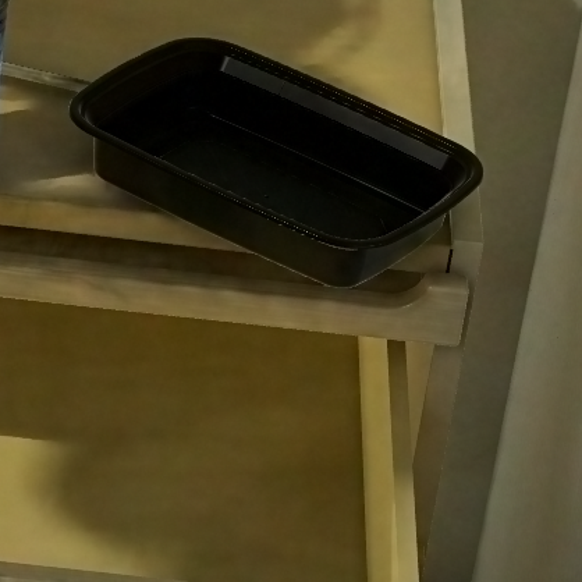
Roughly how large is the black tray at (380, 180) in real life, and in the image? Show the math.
Actual size: about 21.7 cm
Opposite edges: (96, 79), (434, 233)
Apparent size = sqrt((434 - 96)^2 + (233 - 79)^2) = 371 px
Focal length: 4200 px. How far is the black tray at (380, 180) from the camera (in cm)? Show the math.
Distance from the camera = focal length * actual size / apparent size = 4200 * 21.7 / 371 = 245.7 cm
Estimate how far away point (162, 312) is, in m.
2.395
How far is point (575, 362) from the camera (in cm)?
267.5
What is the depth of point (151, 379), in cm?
257.2
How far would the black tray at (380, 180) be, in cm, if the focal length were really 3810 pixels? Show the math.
Distance from the camera = focal length * actual size / apparent size = 3810 * 21.7 / 371 = 222.8 cm
